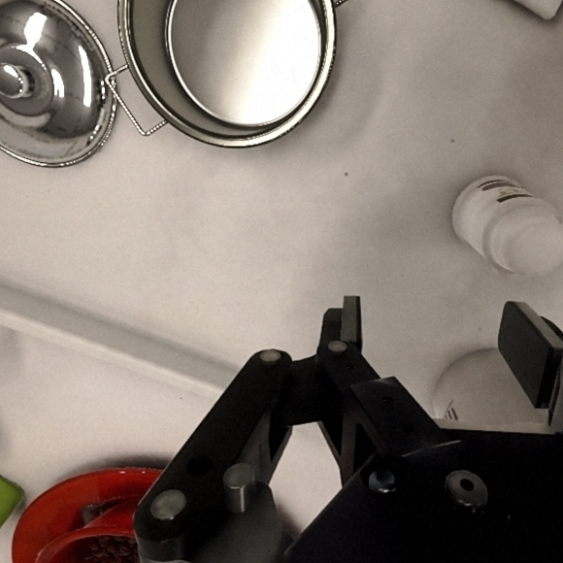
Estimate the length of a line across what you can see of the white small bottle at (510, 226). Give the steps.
Physical size ≈ 3.8 cm
Opposite edges: (487, 261), (532, 195)
Apparent size = √((532 - 487)² + (261 - 195)²) = 80 px
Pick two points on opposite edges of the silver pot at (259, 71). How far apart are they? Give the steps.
Physical size ≈ 9.9 cm
Opposite edges: (117, 6), (336, 40)
Apparent size = √((336 - 117)² + (40 - 6)²) = 222 px
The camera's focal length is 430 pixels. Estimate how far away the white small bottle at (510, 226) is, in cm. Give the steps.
Distance = focal length × physical size / apparent size = 430 × 3.8 / 80 = 20.4 cm
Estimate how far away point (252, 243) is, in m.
0.270
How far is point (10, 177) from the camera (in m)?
0.260
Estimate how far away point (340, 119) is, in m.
0.241
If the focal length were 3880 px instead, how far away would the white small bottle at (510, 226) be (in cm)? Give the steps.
Distance = focal length × physical size / apparent size = 3880 × 3.8 / 80 = 184.3 cm
